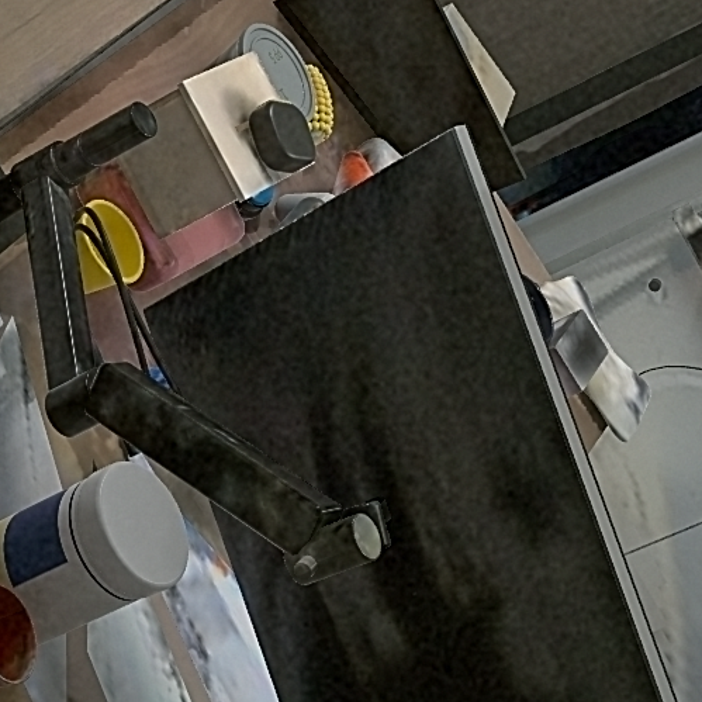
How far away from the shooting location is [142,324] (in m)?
2.641

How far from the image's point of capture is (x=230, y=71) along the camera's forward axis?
285.6 centimetres

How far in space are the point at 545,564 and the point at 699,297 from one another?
6.603ft

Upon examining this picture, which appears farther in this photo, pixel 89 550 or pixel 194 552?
pixel 194 552

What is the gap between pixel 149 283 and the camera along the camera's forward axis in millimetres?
2857

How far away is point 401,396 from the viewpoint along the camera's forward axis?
2471 mm

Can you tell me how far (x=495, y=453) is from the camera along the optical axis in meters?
2.437

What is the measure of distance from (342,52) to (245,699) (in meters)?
0.868

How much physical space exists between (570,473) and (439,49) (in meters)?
0.944

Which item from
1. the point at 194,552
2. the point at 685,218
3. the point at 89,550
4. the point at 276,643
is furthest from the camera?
the point at 685,218

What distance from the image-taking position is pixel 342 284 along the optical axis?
2.504 m

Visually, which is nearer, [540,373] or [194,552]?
[540,373]

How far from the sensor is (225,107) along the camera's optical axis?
9.262 ft

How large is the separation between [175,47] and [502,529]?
0.886 m

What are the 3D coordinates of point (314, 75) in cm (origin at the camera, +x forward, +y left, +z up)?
(323.7, 4.0, 30.2)

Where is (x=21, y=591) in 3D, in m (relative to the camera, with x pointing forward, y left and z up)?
(2.393, 0.265, -0.193)

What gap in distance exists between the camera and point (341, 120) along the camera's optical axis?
3.351 meters
